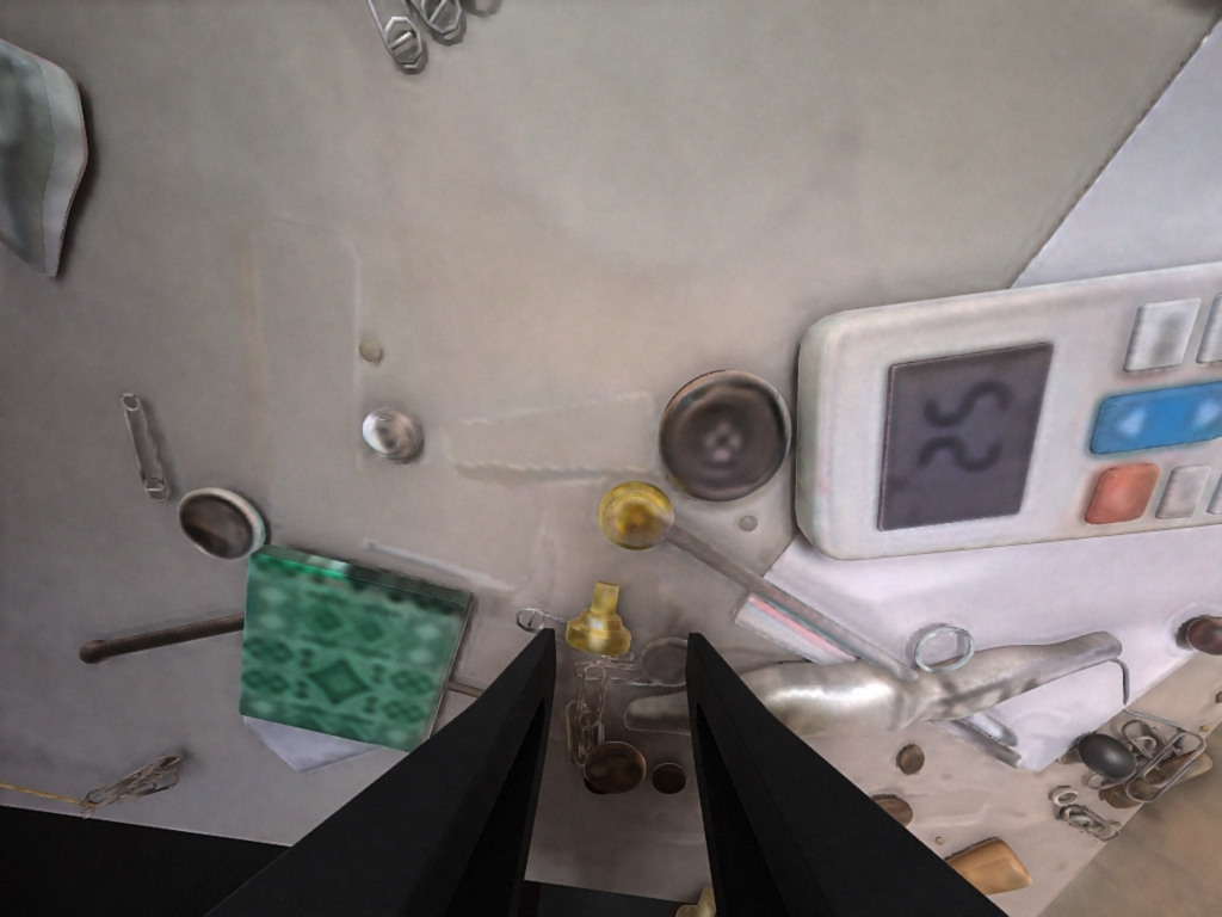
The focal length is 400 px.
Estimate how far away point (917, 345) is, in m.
0.076
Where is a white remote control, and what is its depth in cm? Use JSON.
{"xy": [877, 401], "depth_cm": 7.9}
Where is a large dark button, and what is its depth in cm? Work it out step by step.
Pixel: (722, 408)
Edge pixels: (674, 484), (772, 386)
Size in pixels = sqrt((772 - 674)**2 + (484 - 386)**2) = 139 px
Physical size ~ 3.2 cm
Distance from the camera = focal length * physical size / size in pixels = 400 * 3.2 / 139 = 9.2 cm
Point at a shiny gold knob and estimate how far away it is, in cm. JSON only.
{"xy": [599, 634], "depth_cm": 10.3}
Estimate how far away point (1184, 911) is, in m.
0.128
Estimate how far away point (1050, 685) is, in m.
0.122
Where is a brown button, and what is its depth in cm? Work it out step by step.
Pixel: (605, 768)
Edge pixels: (583, 767), (645, 767)
Size in pixels = 645 - 583 = 62 px
Physical size ~ 2.0 cm
Distance from the camera = focal length * physical size / size in pixels = 400 * 2.0 / 62 = 12.9 cm
